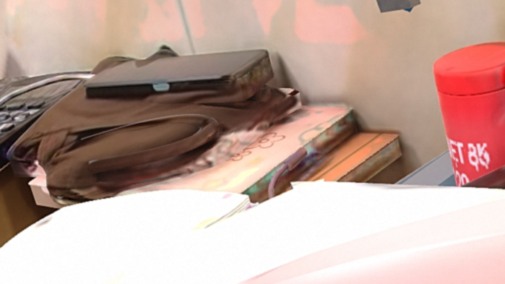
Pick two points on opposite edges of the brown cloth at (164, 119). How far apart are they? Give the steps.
Real span ≈ 24.0 cm
Edges: (10, 162), (277, 88)
Apparent span = √((277 − 10)² + (162 − 88)²) = 277 px
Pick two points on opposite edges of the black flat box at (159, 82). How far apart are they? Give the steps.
Real span ≈ 17.3 cm
Edges: (85, 89), (274, 73)
Apparent span = √((274 − 85)² + (89 − 73)²) = 190 px
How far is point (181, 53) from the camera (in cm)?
107.0
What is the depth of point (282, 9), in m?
0.952
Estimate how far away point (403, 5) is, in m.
0.518
